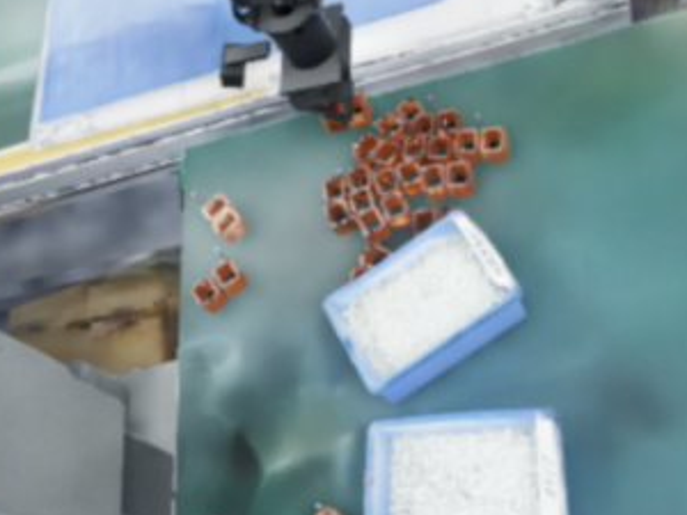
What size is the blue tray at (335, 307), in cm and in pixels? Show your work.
True span ≈ 16.3 cm
Edge pixels: (350, 356), (500, 256)
Span in the image = √((500 - 350)² + (356 - 256)²) = 180 px
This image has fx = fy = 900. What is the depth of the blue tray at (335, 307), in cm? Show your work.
Distance from the camera = focal length · true span / span in the image = 900 · 16.3 / 180 = 81.5 cm
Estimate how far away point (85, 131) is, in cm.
114.2
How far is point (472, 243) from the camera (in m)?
0.84
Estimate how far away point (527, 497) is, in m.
0.74
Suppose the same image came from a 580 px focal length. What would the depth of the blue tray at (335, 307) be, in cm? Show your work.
Distance from the camera = focal length · true span / span in the image = 580 · 16.3 / 180 = 52.5 cm
